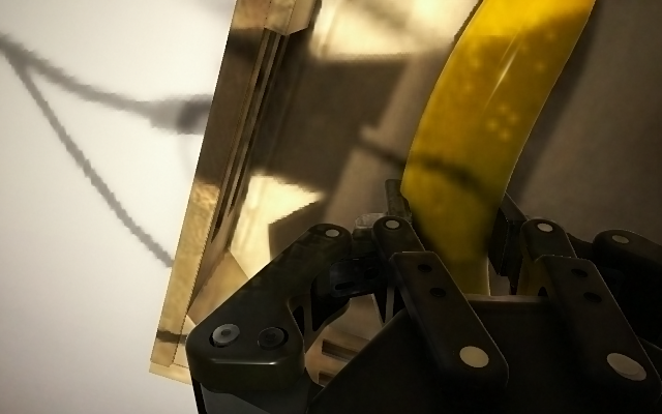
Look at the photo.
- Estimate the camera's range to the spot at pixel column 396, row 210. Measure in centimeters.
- 14 cm
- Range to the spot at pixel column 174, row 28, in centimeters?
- 15 cm
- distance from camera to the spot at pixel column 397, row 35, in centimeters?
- 15 cm
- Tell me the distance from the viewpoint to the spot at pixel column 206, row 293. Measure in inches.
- 6 in
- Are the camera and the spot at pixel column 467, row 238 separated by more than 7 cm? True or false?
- true
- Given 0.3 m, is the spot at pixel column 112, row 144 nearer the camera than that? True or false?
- true
